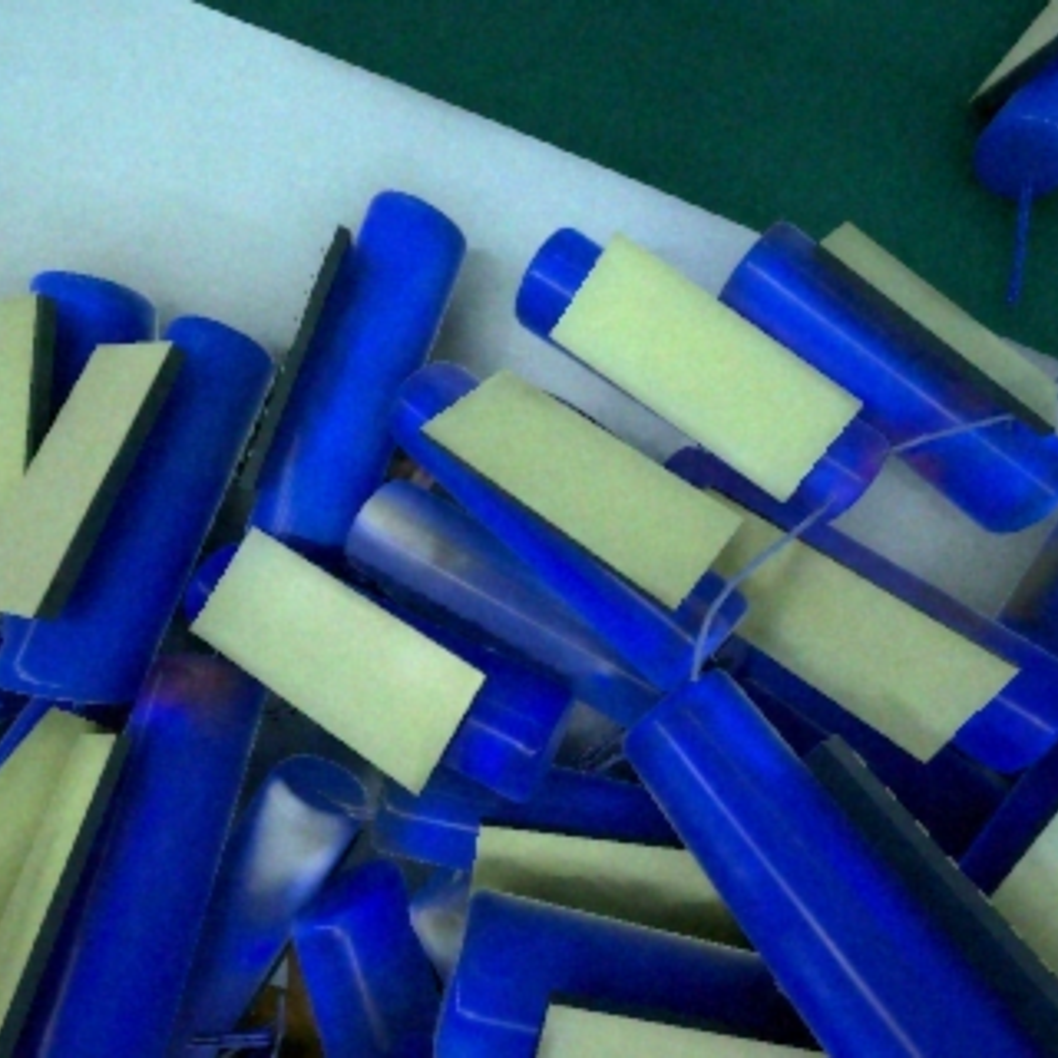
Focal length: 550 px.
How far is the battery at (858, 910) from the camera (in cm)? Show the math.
Actual span ≈ 2.3 cm
Edges: (777, 985), (935, 842)
Span in the image = sqrt((935 - 777)^2 + (985 - 842)^2) = 213 px
Depth = focal length * actual span / span in the image = 550 * 2.3 / 213 = 5.9 cm
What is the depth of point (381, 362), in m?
0.094
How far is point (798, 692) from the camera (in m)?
0.087
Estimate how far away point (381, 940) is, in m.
0.089
